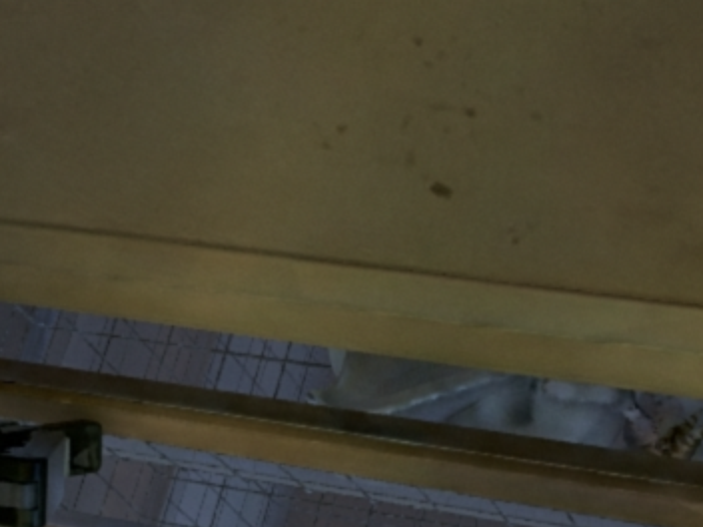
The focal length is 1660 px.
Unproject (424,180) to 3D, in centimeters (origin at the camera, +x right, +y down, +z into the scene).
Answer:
(2.4, -2.7, 54.8)

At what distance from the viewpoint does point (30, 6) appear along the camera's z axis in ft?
2.049

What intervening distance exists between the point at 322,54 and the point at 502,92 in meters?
0.067

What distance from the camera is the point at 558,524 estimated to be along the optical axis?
0.774 meters

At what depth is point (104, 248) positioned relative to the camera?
0.563 metres

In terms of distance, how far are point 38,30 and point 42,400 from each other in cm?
16.3

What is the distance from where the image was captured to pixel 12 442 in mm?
647

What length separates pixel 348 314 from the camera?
0.534 meters

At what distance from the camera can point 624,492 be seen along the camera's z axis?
2.026 ft

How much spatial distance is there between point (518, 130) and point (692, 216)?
0.065 m

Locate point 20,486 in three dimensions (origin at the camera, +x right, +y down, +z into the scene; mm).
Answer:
(-120, 81, 593)

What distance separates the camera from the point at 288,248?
54.6 cm

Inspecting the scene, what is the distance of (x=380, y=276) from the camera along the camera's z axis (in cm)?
53.4

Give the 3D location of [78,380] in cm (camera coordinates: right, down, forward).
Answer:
(-11.4, 4.9, 68.8)

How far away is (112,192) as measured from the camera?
57.4 centimetres
